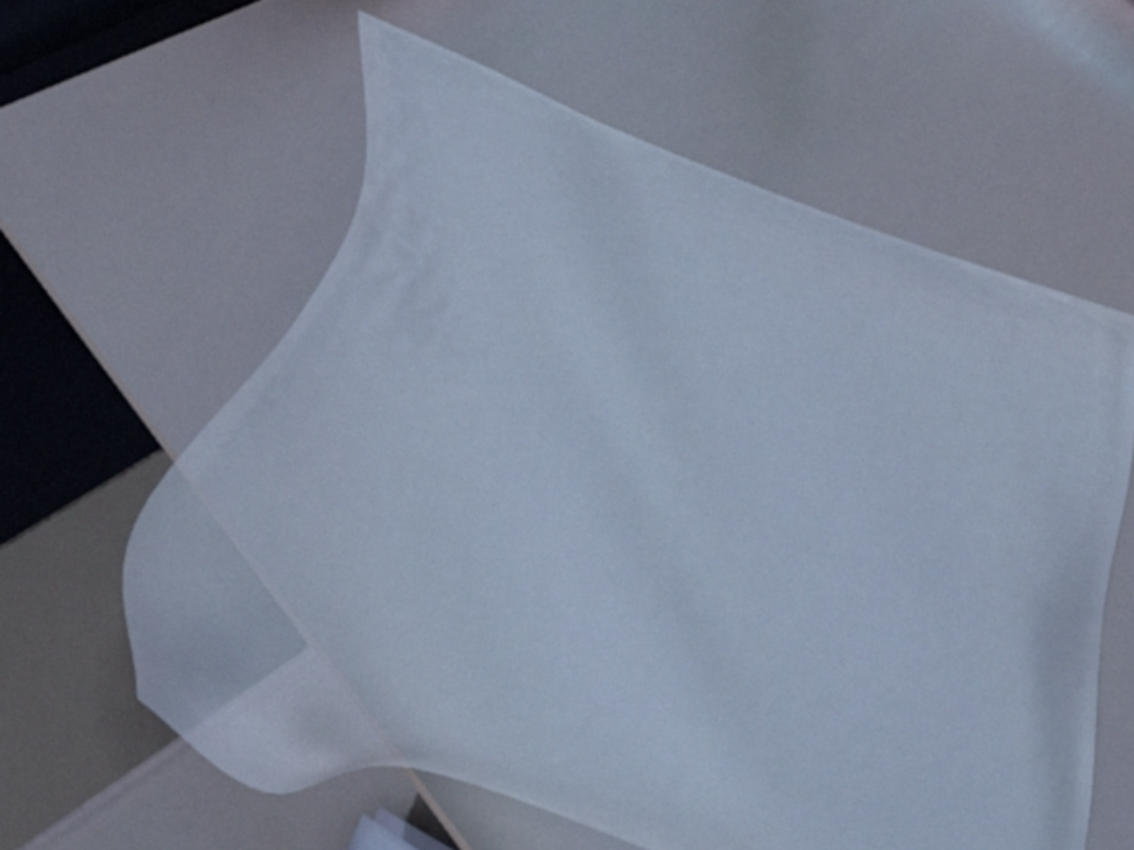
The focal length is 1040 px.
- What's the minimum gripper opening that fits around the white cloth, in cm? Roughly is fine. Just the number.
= 12
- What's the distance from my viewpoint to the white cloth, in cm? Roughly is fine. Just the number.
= 13
